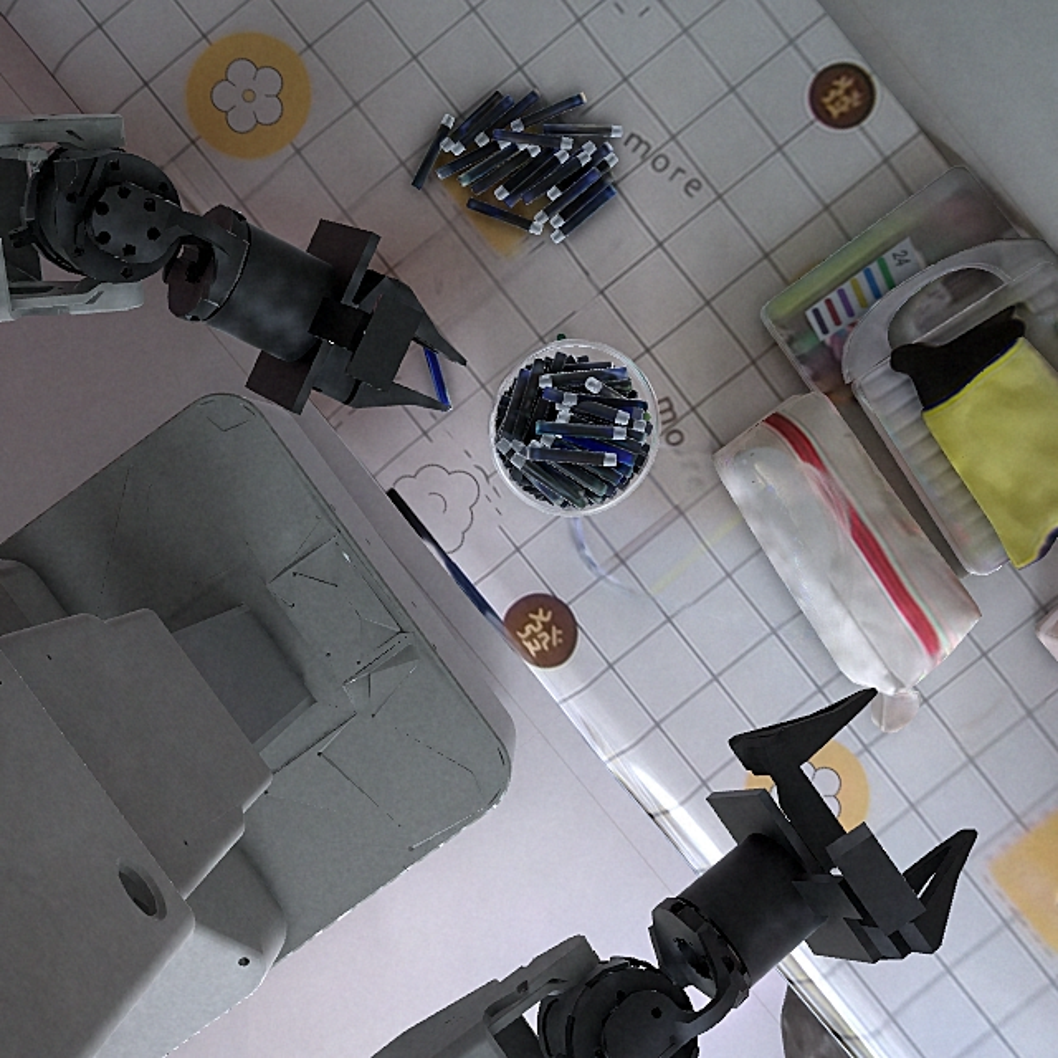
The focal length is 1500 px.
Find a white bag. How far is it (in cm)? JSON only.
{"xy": [890, 635], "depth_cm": 89.6}
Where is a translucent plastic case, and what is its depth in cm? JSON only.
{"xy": [898, 430], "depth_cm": 92.5}
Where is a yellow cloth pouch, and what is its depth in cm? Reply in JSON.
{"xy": [989, 367], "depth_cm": 90.1}
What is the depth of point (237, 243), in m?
0.733
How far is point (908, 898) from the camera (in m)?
0.675
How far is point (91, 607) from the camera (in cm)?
148.1
